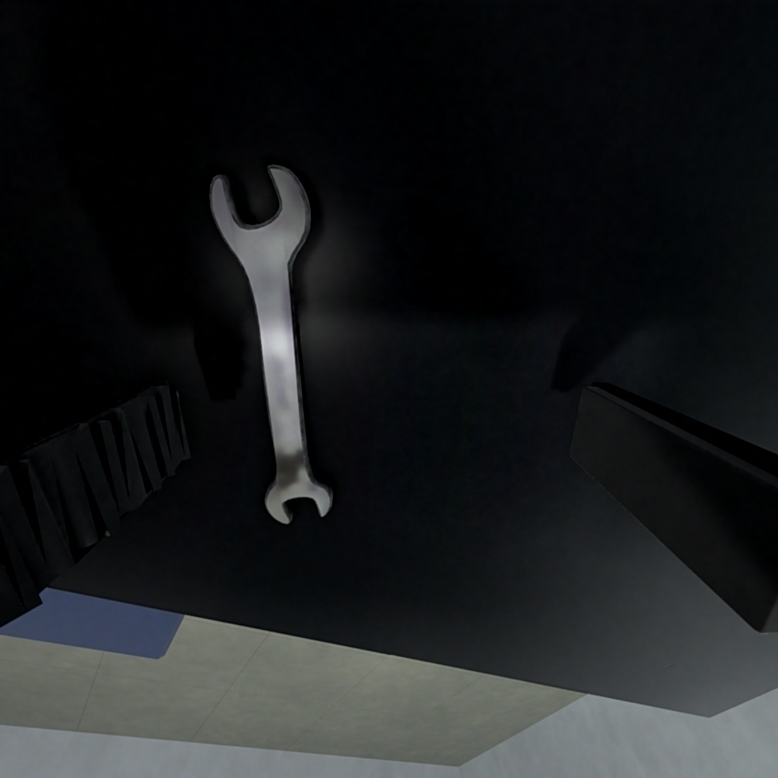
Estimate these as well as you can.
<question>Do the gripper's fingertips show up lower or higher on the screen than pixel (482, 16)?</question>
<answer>Lower</answer>
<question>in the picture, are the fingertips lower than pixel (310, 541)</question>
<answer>No</answer>
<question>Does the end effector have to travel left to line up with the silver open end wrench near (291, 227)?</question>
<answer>Yes</answer>
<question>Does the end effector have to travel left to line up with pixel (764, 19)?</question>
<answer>No</answer>
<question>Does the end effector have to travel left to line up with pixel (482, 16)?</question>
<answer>No</answer>
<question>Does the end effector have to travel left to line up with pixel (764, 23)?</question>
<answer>No</answer>
